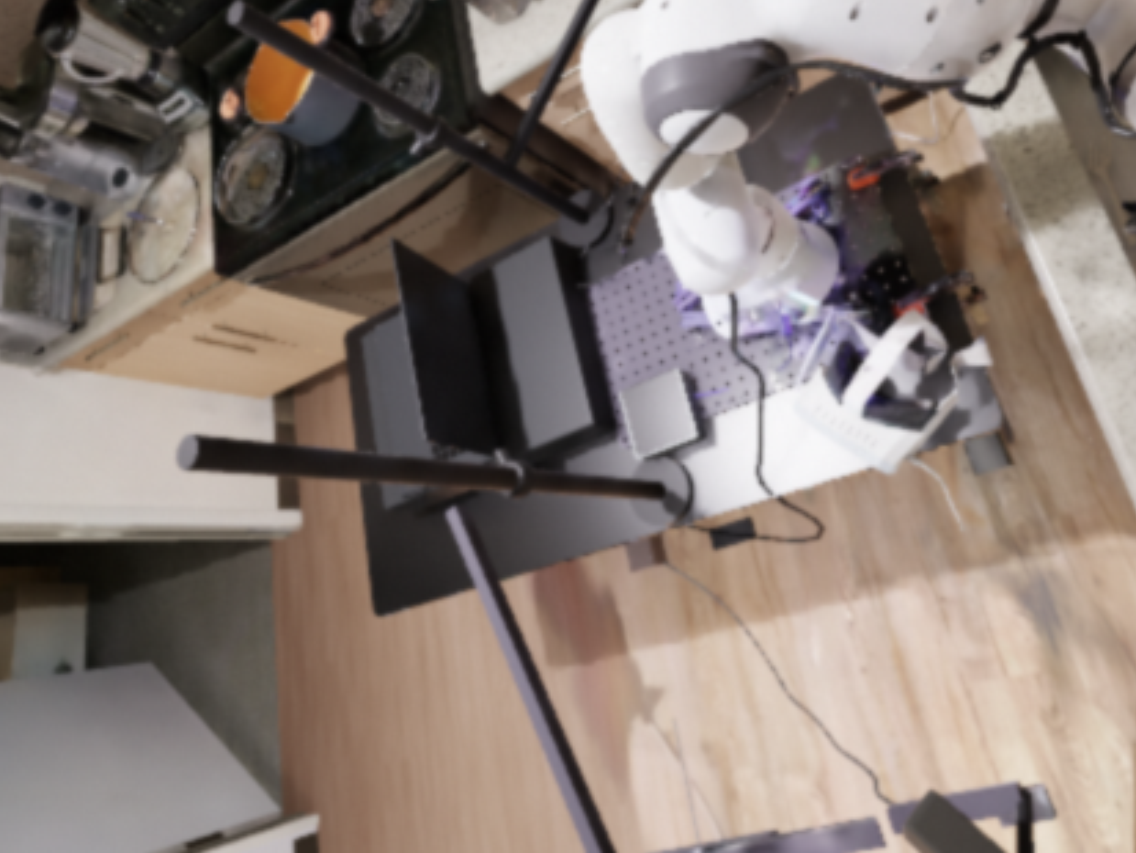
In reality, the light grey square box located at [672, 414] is 0.12 m wide.
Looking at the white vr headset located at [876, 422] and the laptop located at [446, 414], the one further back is the laptop.
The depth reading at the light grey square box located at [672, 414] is 1.28 m.
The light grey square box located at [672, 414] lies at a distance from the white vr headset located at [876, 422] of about 0.32 m.
